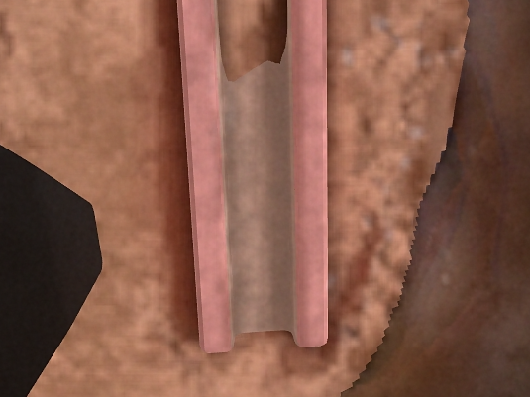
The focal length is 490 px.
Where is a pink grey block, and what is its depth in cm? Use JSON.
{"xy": [277, 125], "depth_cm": 16.8}
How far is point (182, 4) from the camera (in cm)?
14.6
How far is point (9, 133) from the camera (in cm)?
15.3
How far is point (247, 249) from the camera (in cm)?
17.7
